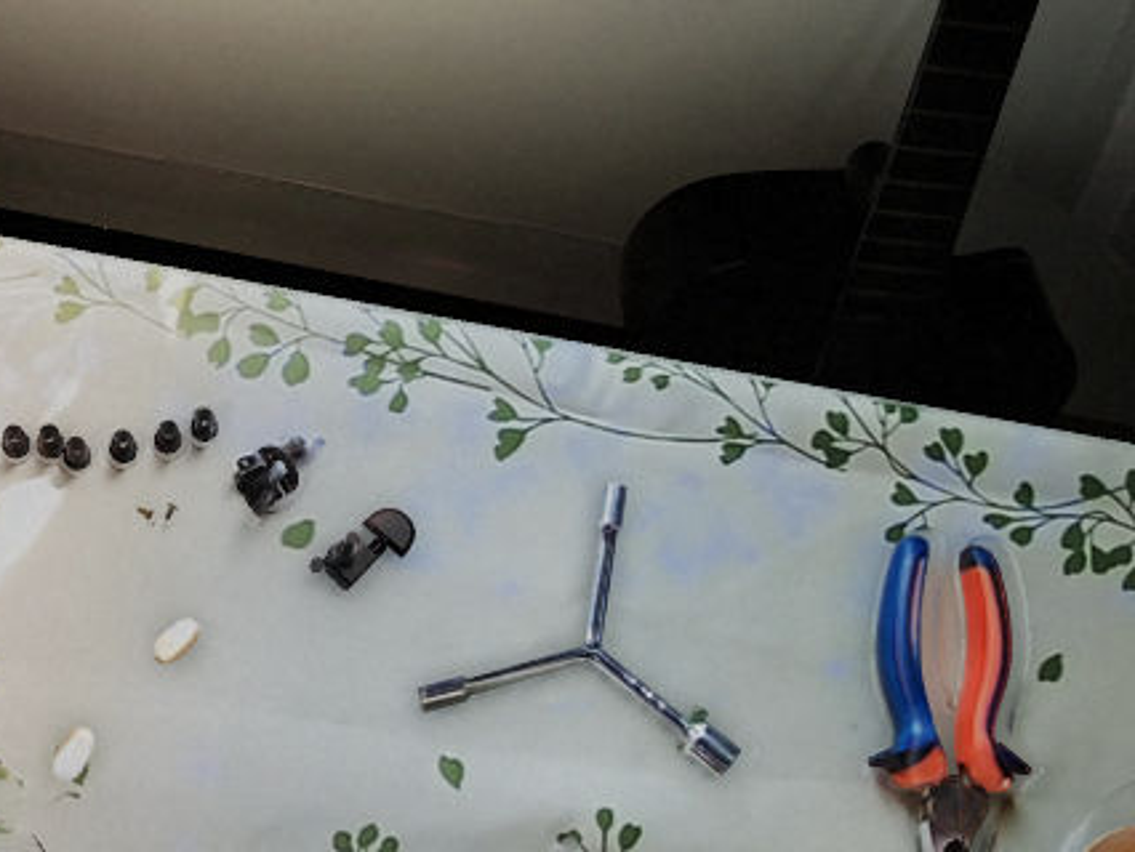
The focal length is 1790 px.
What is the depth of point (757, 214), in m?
1.043
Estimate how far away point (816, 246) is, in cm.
101.9
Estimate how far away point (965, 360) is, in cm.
107.3
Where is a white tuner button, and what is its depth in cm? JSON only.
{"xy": [78, 757], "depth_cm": 66.9}
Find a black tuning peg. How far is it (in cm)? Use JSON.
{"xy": [257, 485], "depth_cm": 71.0}
